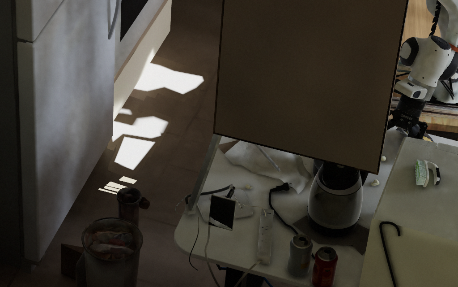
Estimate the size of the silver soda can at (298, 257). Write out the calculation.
True size ≈ 12.8 cm
Edge pixels: (296, 276), (302, 234)
Size in pixels = √((302 − 296)² + (276 − 234)²) = 42 px
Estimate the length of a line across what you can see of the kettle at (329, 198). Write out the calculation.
True size ≈ 16.0 cm
Edge pixels: (309, 193), (361, 207)
Size in pixels = √((361 − 309)² + (207 − 193)²) = 54 px
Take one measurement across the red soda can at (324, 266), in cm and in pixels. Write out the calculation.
True size ≈ 6.4 cm
Edge pixels: (314, 265), (336, 269)
Size in pixels = √((336 − 314)² + (269 − 265)²) = 22 px
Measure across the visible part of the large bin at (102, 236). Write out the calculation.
True size ≈ 17.8 cm
Edge pixels: (84, 252), (139, 252)
Size in pixels = 139 − 84 = 55 px
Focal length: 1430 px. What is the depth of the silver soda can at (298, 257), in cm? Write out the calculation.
Depth = focal length × true size ÷ size in pixels = 1430 × 12.8 ÷ 42 = 435.8 cm
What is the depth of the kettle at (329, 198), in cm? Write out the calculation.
Depth = focal length × true size ÷ size in pixels = 1430 × 16.0 ÷ 54 = 423.7 cm
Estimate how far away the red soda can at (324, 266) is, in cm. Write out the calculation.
Depth = focal length × true size ÷ size in pixels = 1430 × 6.4 ÷ 22 = 416.0 cm
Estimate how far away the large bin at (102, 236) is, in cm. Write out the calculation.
Depth = focal length × true size ÷ size in pixels = 1430 × 17.8 ÷ 55 = 462.8 cm
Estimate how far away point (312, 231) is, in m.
4.286
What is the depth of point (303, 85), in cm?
365.9
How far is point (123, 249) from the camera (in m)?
4.576
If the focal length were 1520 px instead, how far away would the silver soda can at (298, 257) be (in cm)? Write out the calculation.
Depth = focal length × true size ÷ size in pixels = 1520 × 12.8 ÷ 42 = 463.2 cm
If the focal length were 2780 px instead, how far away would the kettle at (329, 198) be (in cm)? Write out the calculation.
Depth = focal length × true size ÷ size in pixels = 2780 × 16.0 ÷ 54 = 823.7 cm
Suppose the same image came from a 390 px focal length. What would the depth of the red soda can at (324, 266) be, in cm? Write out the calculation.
Depth = focal length × true size ÷ size in pixels = 390 × 6.4 ÷ 22 = 113.5 cm
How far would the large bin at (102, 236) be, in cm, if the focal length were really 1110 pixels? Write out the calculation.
Depth = focal length × true size ÷ size in pixels = 1110 × 17.8 ÷ 55 = 359.2 cm
